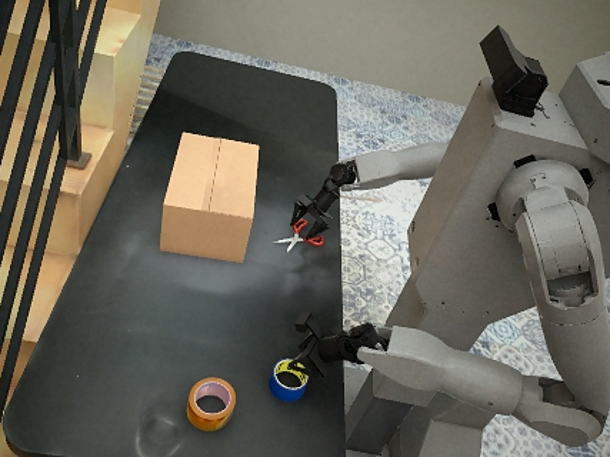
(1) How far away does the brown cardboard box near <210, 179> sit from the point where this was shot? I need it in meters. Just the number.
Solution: 1.58
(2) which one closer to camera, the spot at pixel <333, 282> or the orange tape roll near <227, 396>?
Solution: orange tape roll near <227, 396>
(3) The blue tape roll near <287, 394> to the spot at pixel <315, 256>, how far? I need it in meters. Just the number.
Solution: 0.51
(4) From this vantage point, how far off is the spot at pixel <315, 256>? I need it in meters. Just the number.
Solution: 1.70
